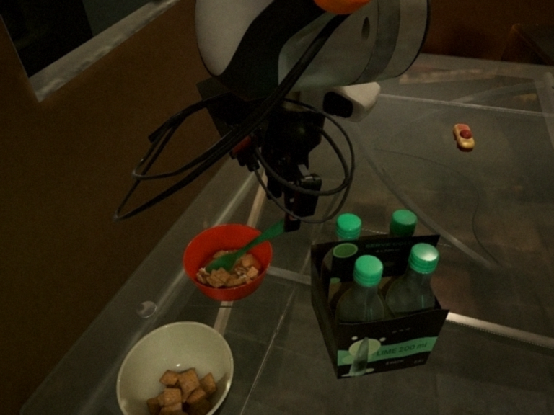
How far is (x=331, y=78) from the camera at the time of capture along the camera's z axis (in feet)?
0.978

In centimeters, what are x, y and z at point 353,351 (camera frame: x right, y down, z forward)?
(7.9, 14.9, 41.0)

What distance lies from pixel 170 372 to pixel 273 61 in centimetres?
35.5

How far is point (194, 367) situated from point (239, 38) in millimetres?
359

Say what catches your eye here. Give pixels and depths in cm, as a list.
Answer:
- cereal square (220,279): 53.0 cm
- green spoon (229,264): 56.3 cm

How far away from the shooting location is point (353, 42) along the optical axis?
278mm

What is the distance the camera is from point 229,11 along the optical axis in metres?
0.244

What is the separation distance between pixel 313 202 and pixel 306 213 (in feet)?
0.063

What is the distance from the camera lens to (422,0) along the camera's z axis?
288 mm

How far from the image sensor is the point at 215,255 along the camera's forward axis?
1.902 feet

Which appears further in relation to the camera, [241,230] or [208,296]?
[241,230]

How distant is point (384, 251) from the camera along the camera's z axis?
395mm

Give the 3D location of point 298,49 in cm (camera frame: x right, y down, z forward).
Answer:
(1.4, -10.2, 25.5)

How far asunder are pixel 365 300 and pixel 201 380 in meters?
0.206

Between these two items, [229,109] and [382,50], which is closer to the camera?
[382,50]

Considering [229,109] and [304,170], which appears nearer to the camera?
[229,109]

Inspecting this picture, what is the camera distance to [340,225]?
399mm

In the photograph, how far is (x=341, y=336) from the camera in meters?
0.385
